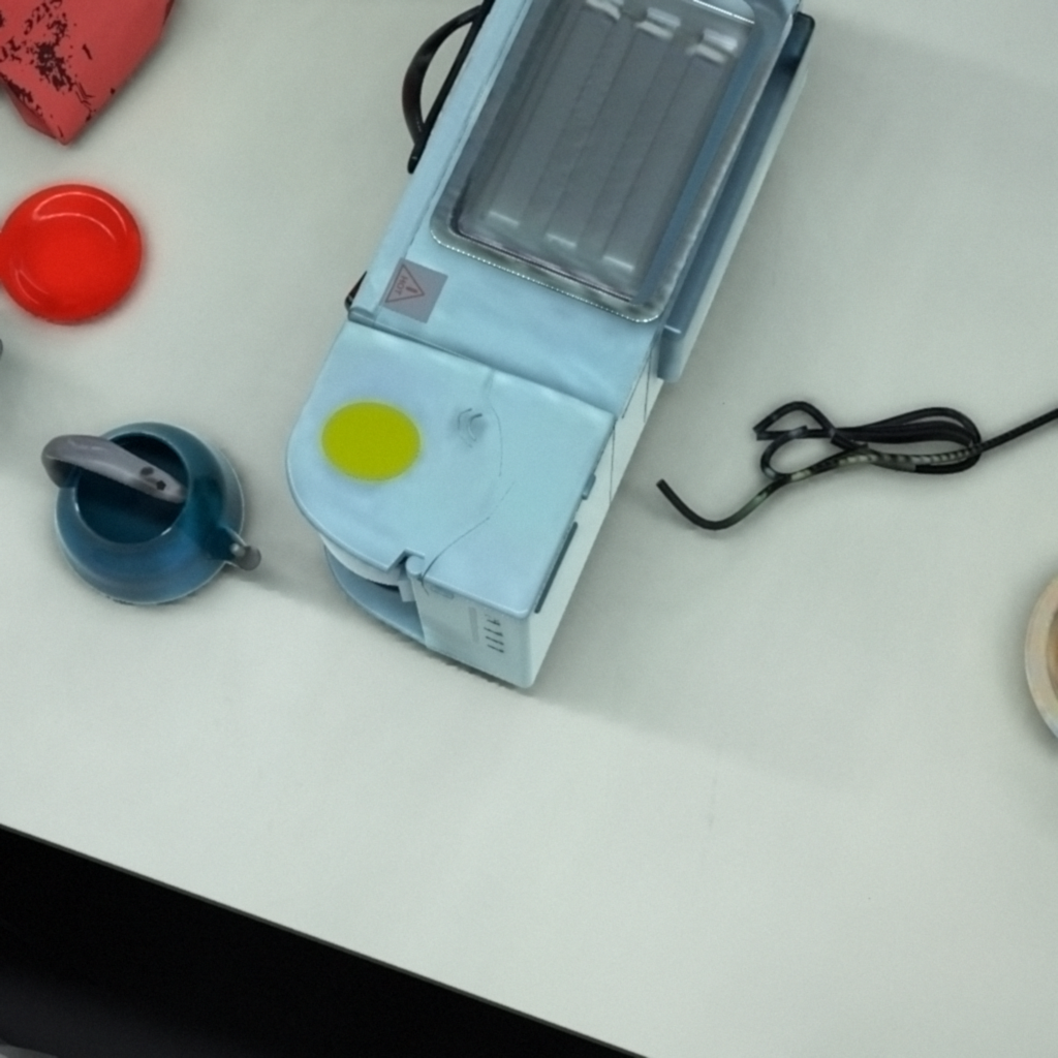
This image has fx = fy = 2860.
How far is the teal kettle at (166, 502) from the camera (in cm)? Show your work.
Physical span ≈ 12.4 cm
Opposite edges: (56, 535), (238, 481)
Span in the image = √((238 - 56)² + (535 - 481)²) = 190 px
Distance from the camera = focal length × physical span / span in the image = 2860 × 12.4 / 190 = 186.7 cm
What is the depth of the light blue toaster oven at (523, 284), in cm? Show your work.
Physical span ≈ 20.5 cm
Opposite edges: (387, 227), (689, 355)
Span in the image = √((689 - 387)² + (355 - 227)²) = 328 px
Distance from the camera = focal length × physical span / span in the image = 2860 × 20.5 / 328 = 178.8 cm
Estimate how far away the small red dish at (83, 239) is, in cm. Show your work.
Physical span ≈ 10.0 cm
Opposite edges: (70, 183), (70, 321)
Span in the image = 321 - 183 = 138 px
Distance from the camera = focal length × physical span / span in the image = 2860 × 10.0 / 138 = 207.2 cm
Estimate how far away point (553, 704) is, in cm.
187.2
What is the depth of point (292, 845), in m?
1.85
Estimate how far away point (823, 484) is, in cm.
190.9
